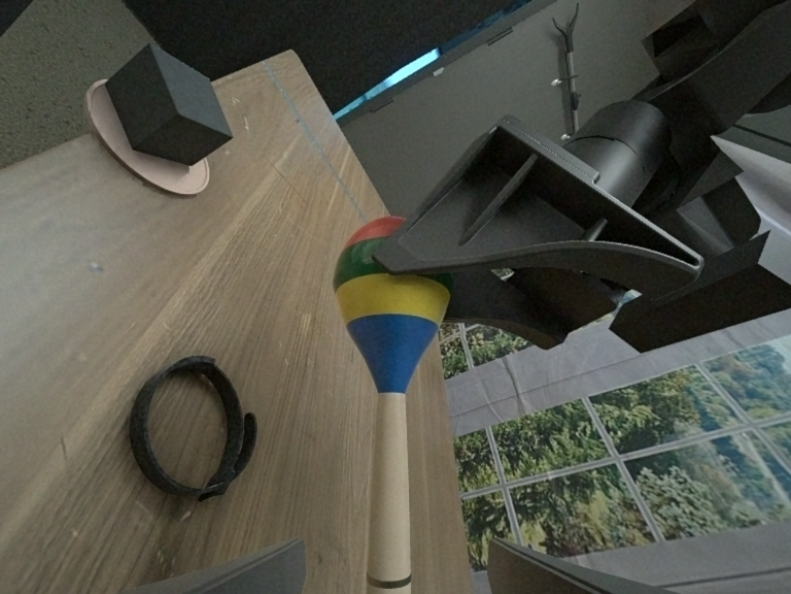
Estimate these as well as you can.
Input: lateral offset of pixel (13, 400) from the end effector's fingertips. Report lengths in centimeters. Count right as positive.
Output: -17.5
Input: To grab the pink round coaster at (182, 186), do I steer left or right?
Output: left
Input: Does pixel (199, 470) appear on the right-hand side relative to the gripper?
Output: no
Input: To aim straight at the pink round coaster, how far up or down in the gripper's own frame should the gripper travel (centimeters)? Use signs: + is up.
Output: 11.8
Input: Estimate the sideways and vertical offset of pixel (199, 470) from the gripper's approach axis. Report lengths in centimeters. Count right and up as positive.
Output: (-12.7, -6.9)
